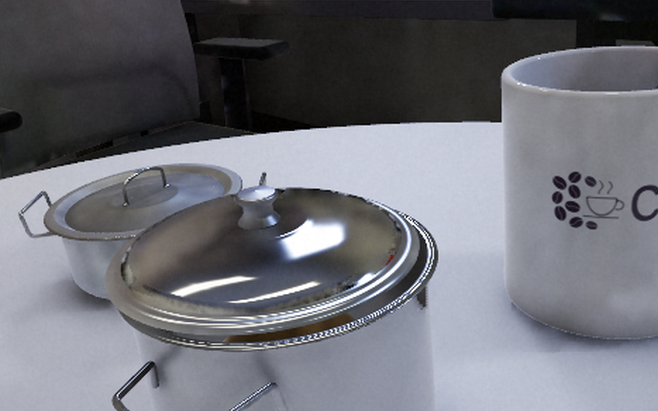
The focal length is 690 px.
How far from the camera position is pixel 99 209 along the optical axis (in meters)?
0.35

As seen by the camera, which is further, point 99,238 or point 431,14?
point 431,14

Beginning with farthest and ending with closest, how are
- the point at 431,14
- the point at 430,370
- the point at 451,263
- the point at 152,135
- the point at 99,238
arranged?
the point at 152,135
the point at 431,14
the point at 451,263
the point at 99,238
the point at 430,370

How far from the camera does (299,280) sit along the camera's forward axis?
0.579ft

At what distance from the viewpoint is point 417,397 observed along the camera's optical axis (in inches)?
7.77

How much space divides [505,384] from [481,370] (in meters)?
0.01

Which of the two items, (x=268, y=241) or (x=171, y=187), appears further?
(x=171, y=187)

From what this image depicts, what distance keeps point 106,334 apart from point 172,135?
47.16 inches

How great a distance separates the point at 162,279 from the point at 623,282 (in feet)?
0.55

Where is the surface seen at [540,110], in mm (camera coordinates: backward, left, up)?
(-248, -76, 34)

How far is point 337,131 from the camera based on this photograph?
57.0cm

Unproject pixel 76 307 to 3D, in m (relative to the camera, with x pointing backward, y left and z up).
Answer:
(-0.336, 0.123, -0.050)

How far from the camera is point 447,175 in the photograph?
17.76 inches

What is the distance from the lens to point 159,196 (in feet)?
1.16

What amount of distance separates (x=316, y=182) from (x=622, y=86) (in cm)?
21.4

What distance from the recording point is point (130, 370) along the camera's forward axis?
0.924 ft

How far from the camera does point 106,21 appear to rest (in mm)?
1352

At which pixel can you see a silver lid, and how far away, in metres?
[268,259], 0.185 metres
